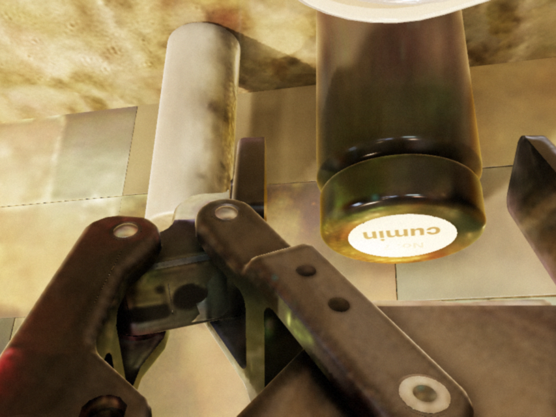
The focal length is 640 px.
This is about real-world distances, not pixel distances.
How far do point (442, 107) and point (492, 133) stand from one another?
6.8 centimetres

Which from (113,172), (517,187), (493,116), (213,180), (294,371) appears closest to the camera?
(294,371)

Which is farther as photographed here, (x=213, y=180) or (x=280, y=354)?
(x=213, y=180)

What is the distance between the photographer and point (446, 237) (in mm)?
183

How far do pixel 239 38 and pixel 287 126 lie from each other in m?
0.040

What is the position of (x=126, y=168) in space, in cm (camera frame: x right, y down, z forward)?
(-6.3, -1.7, 26.4)

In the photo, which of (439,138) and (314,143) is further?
(314,143)

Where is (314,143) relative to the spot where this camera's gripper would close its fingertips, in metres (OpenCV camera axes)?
(-0.015, -0.013, 0.076)

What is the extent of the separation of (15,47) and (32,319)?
0.184 meters

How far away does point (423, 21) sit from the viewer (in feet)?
0.620

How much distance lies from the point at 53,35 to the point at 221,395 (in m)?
0.146

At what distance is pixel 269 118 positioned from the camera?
260 millimetres

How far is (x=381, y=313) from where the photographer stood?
3.52 inches

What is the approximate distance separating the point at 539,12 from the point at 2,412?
0.214m

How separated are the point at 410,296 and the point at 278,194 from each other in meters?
0.063

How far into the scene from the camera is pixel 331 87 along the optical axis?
0.628ft

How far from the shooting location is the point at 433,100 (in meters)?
0.177

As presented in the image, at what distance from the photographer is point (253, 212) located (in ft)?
0.401

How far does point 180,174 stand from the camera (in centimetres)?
20.2

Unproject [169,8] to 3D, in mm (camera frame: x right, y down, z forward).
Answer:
(-39, -71, 227)

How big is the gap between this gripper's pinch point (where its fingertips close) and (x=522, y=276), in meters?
0.071

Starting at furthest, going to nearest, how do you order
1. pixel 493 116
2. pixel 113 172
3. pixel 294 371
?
pixel 113 172 → pixel 493 116 → pixel 294 371

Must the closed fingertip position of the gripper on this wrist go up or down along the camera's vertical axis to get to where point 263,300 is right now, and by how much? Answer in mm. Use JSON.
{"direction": "down", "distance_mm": 27}

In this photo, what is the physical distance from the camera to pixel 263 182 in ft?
0.454

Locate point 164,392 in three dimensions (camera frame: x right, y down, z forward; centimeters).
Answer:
(-3.8, 6.2, 21.6)

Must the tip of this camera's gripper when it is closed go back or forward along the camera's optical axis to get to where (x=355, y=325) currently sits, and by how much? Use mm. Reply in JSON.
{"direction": "back", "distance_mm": 87}

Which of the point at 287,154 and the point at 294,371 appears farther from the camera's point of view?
the point at 287,154
